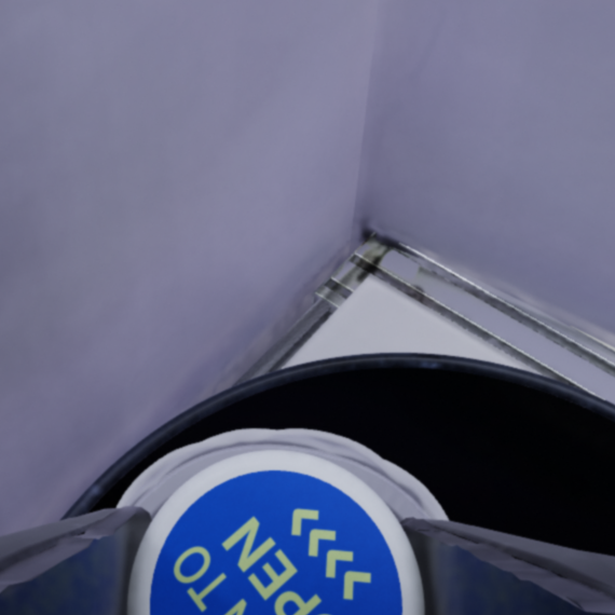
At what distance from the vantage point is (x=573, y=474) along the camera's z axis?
299 mm

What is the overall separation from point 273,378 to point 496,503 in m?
0.12

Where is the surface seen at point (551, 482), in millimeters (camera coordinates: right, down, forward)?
(80, 57, 308)

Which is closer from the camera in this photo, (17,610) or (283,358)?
(17,610)

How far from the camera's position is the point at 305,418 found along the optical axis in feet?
0.96

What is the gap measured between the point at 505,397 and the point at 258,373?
0.32 meters

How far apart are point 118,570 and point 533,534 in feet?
0.90

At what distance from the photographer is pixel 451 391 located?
11.28 inches

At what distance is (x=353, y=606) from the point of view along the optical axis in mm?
92

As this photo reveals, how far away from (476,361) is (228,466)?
0.18 metres

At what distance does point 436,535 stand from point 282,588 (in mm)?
16

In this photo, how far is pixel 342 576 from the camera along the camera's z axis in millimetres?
93

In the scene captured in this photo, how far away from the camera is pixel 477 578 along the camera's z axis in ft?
0.25

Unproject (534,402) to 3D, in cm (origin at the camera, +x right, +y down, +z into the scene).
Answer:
(6.8, 2.9, 28.0)

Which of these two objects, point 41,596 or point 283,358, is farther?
point 283,358

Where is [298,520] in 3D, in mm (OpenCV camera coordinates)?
(-1, 22, 95)

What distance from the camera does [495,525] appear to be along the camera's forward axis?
34.6 centimetres

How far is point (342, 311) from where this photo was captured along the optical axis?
2.008 ft

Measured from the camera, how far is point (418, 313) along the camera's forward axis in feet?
2.02

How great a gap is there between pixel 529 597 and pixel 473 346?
0.54 metres
